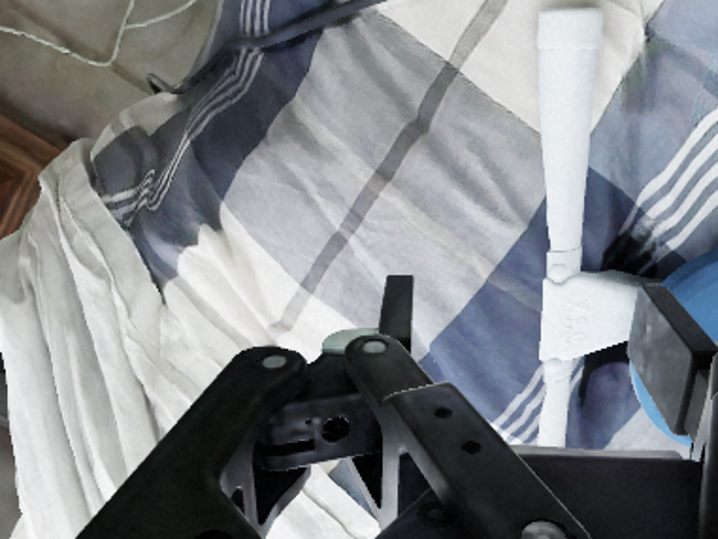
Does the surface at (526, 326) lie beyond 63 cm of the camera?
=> No
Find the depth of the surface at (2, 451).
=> 108.7 cm
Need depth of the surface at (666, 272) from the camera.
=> 35.7 cm
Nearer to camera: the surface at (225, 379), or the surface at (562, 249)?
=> The surface at (225, 379)
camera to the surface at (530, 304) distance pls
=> 34.9 cm
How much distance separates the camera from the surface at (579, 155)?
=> 31.9 cm
